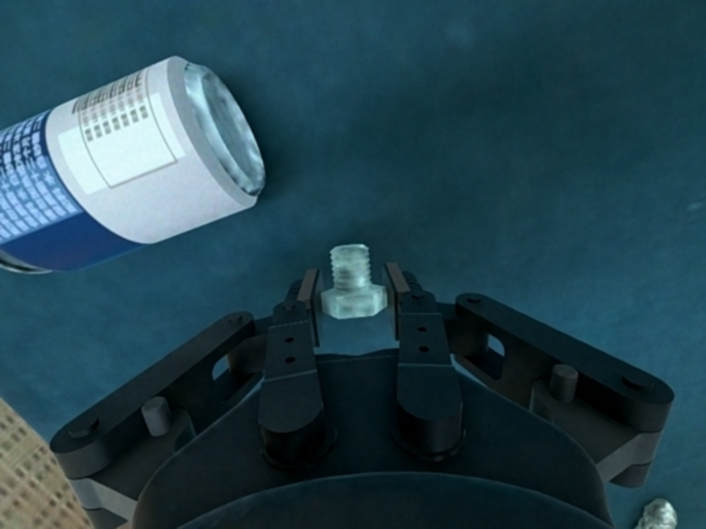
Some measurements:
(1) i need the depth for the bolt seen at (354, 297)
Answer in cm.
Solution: That's 13.7 cm.
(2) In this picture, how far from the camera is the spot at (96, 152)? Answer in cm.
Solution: I'd estimate 11.1 cm.
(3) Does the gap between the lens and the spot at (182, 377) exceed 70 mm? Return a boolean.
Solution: true
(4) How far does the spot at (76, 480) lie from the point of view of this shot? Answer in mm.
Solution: I'd say 66 mm.
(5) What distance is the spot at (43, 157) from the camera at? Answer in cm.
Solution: The depth is 11.2 cm.
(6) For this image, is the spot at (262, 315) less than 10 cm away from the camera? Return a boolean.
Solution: false
